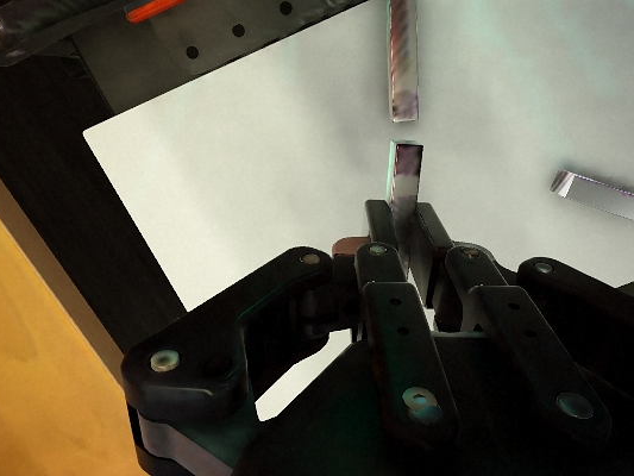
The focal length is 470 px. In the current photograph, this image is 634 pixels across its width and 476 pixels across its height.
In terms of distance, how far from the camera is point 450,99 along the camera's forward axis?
241 mm

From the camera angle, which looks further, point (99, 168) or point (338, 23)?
point (99, 168)

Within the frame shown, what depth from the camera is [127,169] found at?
0.826 feet

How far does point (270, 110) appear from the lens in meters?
0.24

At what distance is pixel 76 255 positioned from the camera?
3.353 feet

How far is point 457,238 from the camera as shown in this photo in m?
0.27

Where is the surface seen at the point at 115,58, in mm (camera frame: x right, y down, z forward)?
(-104, -92, 243)

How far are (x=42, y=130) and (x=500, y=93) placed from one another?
96.0 centimetres

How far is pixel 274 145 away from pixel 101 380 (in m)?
0.16

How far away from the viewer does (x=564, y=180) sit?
0.24 meters

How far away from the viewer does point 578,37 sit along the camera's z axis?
0.23 m

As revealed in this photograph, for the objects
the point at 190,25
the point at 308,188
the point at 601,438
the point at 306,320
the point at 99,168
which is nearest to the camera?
the point at 601,438

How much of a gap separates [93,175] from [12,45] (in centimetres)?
84.0

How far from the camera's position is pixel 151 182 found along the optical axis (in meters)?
0.25

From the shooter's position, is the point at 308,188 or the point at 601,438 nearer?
the point at 601,438

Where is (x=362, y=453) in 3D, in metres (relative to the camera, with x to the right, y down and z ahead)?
(0.007, 0.033, 0.072)

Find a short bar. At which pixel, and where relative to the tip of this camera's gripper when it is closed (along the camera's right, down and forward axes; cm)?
(403, 11), offset (1.2, -10.2, 4.6)

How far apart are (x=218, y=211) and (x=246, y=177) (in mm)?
25
